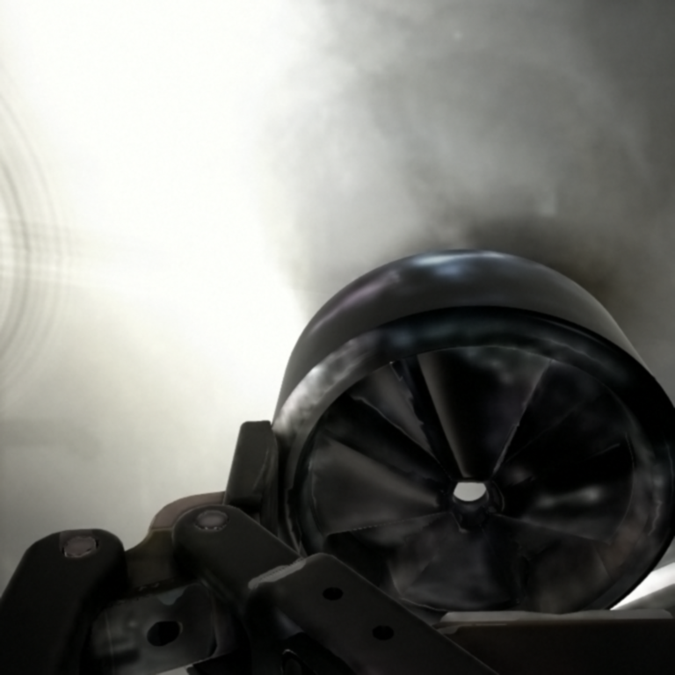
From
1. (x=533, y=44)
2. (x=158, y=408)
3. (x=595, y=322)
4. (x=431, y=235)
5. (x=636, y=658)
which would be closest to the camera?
(x=636, y=658)

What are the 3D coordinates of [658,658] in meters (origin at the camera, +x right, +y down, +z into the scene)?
(0.038, 0.038, 0.086)

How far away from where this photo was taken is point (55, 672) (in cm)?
8.2

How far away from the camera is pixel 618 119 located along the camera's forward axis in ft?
0.570

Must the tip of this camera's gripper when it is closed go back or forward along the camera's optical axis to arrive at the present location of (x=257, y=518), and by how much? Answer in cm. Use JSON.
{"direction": "back", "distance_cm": 5.0}

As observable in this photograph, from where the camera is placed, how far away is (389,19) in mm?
161

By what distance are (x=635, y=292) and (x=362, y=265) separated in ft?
0.248

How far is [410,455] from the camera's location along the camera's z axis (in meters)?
0.152

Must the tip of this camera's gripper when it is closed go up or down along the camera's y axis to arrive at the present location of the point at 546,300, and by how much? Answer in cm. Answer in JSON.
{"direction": "up", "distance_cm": 2.9}

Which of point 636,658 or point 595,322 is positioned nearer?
point 636,658

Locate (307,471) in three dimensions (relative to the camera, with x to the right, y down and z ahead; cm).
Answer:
(-0.6, 2.8, 15.2)

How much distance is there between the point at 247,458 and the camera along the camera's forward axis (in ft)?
0.437

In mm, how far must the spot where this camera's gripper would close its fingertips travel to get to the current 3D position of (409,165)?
66

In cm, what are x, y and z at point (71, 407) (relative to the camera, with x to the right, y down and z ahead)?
(-7.9, 2.1, 21.7)

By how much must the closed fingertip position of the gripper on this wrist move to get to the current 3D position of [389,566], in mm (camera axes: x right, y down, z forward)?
(-15, 32, 3)

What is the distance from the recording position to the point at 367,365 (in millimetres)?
137

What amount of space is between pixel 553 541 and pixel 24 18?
0.168m

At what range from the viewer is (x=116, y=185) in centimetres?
18.1

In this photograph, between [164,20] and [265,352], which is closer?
[164,20]

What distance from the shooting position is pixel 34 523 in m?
0.240

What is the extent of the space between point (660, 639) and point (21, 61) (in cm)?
16.7

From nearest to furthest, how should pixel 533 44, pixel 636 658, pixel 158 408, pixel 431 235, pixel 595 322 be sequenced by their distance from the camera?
pixel 636 658 < pixel 595 322 < pixel 533 44 < pixel 431 235 < pixel 158 408

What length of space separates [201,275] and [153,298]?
1.5 cm

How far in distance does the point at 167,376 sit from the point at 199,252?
41 mm

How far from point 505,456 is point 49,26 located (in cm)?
13.6

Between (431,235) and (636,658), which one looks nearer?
(636,658)

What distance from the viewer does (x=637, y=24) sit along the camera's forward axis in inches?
6.37
